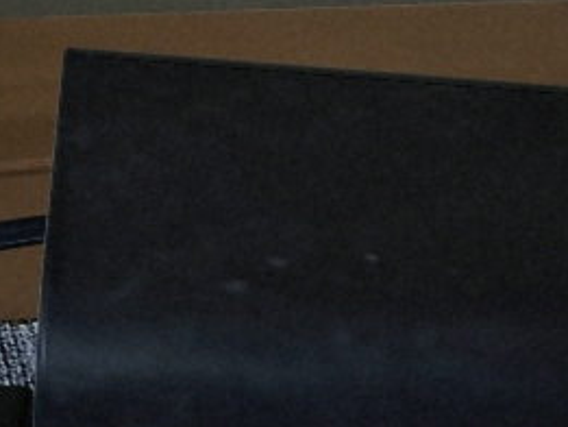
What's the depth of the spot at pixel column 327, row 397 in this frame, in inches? 5.0
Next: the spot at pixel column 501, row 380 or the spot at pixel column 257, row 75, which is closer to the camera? spot at pixel column 501, row 380
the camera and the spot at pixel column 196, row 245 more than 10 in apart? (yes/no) no
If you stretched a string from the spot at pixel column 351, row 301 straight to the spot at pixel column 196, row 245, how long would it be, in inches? 0.6
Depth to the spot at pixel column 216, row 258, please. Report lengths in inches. 5.1
